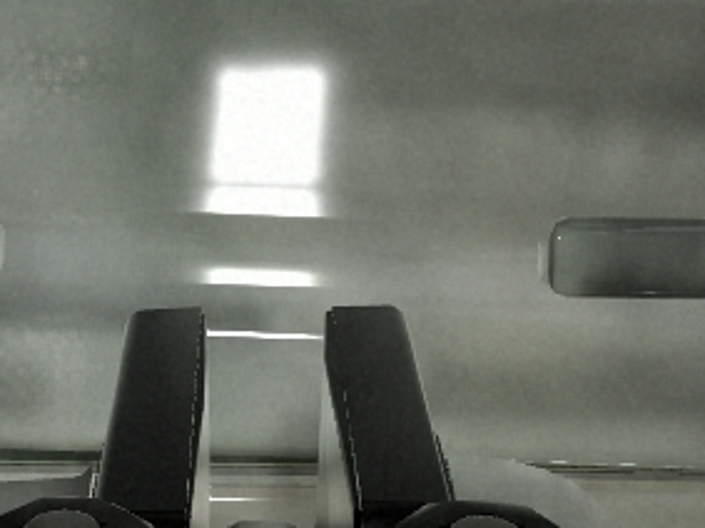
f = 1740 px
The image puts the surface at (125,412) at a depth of 0.125 meters.
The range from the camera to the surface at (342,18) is 0.201 meters.
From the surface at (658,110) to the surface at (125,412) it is 0.102 meters.
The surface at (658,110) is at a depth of 0.207 meters.
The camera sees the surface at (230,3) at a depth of 0.199 meters.
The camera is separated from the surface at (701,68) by 0.206 meters.
